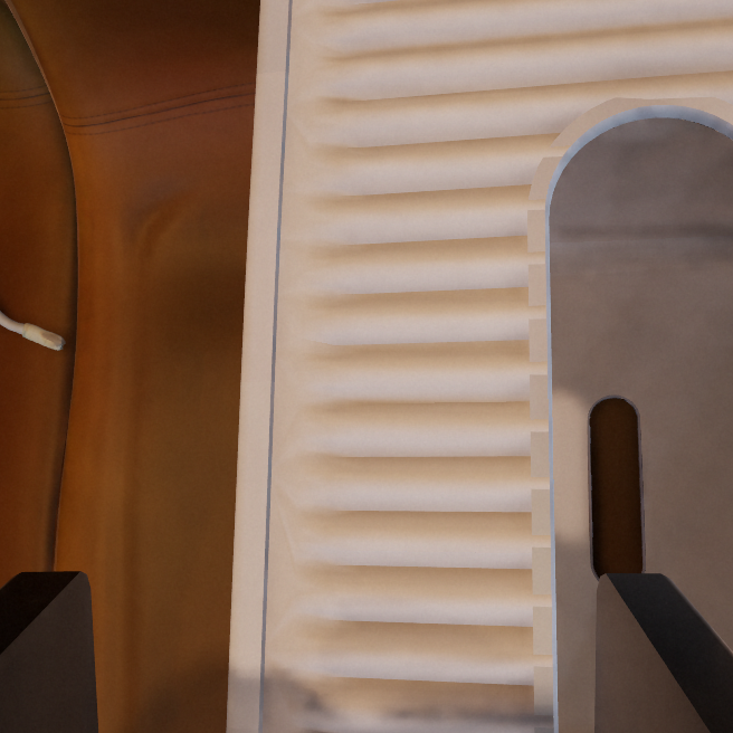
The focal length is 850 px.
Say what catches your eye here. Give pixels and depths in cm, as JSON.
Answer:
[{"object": "thin white cord", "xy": [31, 329], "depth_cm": 51.9}]

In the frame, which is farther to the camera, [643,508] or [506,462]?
[643,508]

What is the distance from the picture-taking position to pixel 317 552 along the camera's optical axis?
10.2cm

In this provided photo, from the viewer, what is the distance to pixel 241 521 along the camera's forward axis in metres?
0.103

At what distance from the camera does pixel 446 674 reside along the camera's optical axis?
0.318ft

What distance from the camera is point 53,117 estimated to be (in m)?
0.512

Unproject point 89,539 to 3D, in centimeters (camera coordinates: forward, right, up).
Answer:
(48.7, -15.7, -9.8)

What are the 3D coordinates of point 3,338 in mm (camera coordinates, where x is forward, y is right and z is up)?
(530, -225, 18)

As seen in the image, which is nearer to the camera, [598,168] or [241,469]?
[241,469]

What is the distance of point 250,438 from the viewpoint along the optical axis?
0.342 feet

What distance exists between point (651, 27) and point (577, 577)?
1.269 feet

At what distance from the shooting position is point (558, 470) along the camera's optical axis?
1.512ft

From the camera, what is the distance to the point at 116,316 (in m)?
0.505

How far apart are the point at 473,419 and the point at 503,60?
0.148ft

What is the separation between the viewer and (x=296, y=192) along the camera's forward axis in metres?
0.109

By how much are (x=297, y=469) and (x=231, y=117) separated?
0.423 metres

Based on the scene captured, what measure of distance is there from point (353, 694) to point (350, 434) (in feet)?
0.098

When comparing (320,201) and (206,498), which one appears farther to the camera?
(206,498)
